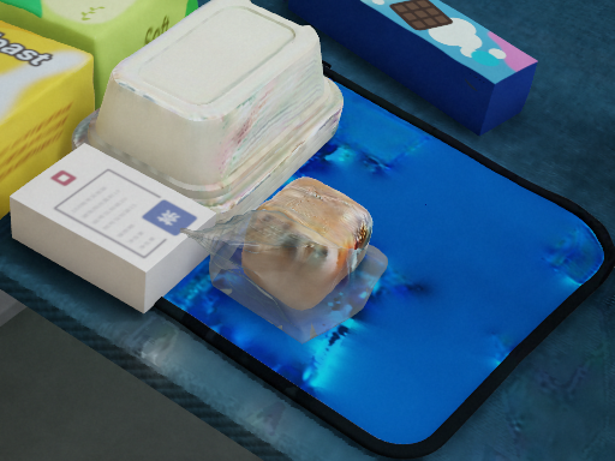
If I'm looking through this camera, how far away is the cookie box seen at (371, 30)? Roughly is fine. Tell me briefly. 92 centimetres or so.
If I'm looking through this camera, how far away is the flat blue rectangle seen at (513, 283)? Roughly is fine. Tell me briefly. 76 centimetres or so.
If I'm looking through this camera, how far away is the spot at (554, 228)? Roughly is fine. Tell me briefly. 81 centimetres or so.
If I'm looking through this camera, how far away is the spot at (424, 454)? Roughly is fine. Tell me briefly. 65 centimetres or so.
